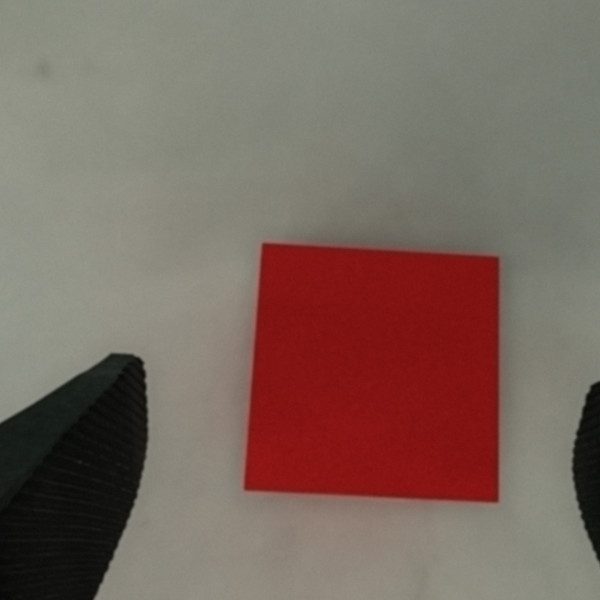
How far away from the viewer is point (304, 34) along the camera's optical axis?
0.655 ft

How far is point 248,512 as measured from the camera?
17.4 cm

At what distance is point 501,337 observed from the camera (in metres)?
0.182

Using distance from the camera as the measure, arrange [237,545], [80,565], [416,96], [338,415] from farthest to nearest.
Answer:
[416,96]
[237,545]
[338,415]
[80,565]

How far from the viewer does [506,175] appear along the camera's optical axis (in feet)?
0.625

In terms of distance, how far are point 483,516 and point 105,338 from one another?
110mm

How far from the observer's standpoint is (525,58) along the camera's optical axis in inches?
7.77

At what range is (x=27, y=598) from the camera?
7.6 cm

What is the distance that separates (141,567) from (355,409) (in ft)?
0.263

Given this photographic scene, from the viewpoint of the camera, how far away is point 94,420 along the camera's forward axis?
92mm

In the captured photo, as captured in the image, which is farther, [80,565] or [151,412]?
[151,412]

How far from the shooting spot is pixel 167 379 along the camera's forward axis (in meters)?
0.181

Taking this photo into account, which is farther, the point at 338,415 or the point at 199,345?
the point at 199,345

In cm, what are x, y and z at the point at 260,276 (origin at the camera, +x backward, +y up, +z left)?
(-13.6, 0.5, 0.8)

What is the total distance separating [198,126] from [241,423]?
85 mm

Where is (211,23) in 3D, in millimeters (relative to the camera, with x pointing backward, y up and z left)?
(-201, 82, 26)

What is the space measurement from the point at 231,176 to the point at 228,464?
0.079 metres

